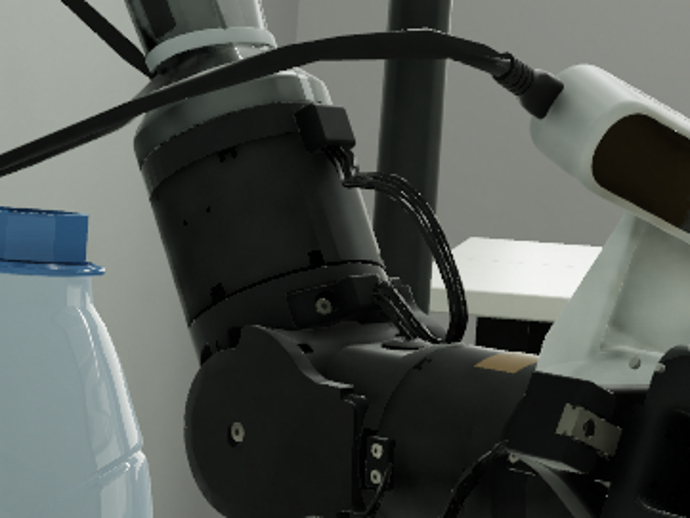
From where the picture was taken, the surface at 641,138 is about 0.80 m away.
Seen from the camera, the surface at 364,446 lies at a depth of 0.88 m.
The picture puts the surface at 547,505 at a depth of 0.83 m.
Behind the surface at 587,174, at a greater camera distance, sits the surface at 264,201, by 0.12 m.
